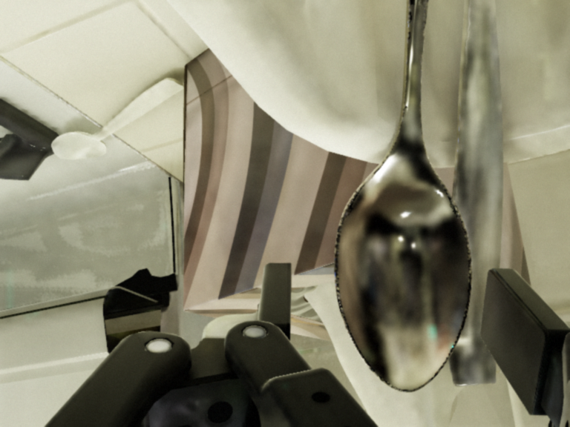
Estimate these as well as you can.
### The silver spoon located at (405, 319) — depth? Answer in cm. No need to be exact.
18 centimeters.

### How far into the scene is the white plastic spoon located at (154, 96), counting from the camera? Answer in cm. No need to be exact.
32 centimeters.

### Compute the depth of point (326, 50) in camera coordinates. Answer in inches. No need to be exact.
6 inches.

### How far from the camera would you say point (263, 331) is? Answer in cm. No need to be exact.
12 centimeters.

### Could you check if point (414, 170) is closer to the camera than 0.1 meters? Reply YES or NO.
NO.

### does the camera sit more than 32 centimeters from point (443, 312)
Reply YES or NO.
NO.

